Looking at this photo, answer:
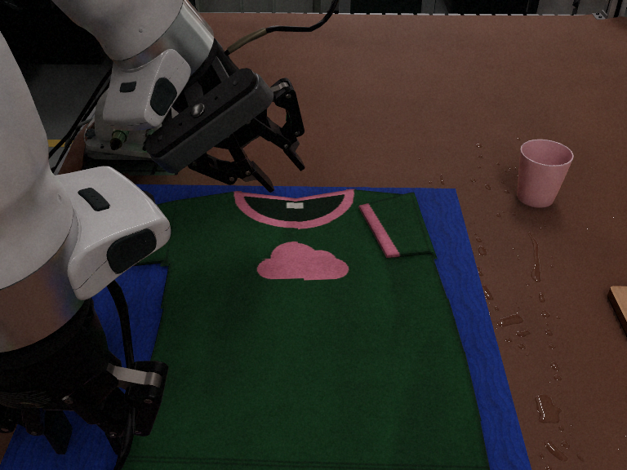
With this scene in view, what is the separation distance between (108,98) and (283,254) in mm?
268

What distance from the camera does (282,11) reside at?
241.1 cm

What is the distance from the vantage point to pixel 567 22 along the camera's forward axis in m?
1.668

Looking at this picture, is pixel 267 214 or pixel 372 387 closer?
pixel 372 387

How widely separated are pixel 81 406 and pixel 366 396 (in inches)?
10.89

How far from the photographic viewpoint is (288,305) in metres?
0.712

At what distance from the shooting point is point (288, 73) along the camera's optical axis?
4.671 feet

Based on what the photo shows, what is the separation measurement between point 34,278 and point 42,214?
3.1 cm

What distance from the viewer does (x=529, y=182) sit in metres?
1.019

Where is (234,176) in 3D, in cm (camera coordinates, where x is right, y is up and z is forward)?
(-8.6, 6.4, 73.4)

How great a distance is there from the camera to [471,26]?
64.66 inches

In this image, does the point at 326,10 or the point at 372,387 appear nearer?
the point at 372,387

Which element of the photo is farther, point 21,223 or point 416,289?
point 416,289

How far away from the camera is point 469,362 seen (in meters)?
0.658

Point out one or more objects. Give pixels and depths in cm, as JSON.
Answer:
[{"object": "pink cup", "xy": [536, 189], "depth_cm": 102.0}]

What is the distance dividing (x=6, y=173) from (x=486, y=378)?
1.624 feet

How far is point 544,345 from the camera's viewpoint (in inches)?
32.31

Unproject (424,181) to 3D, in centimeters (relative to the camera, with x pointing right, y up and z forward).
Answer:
(18.1, 8.8, 110.3)
